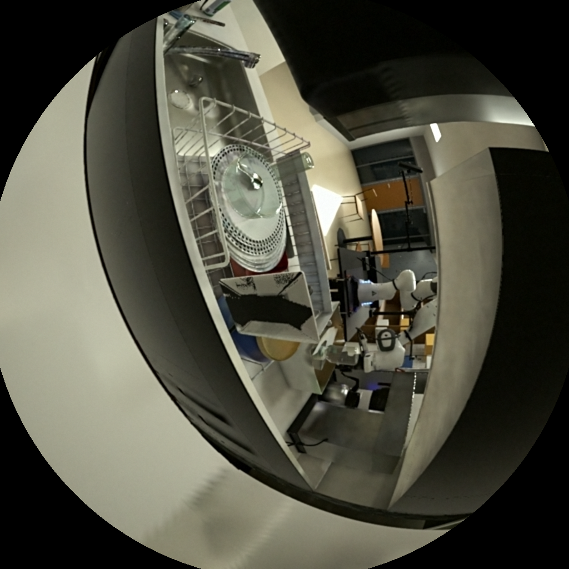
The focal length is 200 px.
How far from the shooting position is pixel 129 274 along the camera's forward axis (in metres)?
0.483

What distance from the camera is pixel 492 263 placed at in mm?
96

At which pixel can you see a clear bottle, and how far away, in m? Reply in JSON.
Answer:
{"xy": [330, 353], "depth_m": 0.598}

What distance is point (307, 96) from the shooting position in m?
0.117

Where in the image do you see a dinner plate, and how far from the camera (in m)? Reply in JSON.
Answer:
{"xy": [230, 237], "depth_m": 0.392}

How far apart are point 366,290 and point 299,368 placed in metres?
0.843

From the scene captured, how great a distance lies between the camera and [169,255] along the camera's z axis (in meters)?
0.286

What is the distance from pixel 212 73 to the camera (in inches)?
21.43

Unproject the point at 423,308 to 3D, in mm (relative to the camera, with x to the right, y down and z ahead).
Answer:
(621, 108, 761)

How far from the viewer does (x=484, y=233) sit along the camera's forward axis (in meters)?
0.104

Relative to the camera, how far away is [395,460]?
430 mm

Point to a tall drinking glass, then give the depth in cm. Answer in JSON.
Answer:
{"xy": [285, 171], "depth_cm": 55.4}

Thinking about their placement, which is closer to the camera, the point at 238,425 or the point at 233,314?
the point at 233,314

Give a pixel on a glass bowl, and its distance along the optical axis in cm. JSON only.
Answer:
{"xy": [234, 187], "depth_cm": 35.1}

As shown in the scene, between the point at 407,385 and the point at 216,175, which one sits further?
the point at 407,385

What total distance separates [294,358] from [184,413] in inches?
44.44

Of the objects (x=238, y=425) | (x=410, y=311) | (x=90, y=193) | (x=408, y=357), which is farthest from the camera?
(x=408, y=357)

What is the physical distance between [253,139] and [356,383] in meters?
1.194

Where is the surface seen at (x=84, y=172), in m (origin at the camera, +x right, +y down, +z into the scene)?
(-1.139, -0.638, 0.631)

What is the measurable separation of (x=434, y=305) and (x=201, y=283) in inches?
35.69

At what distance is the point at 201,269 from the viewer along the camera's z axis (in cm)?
27.4
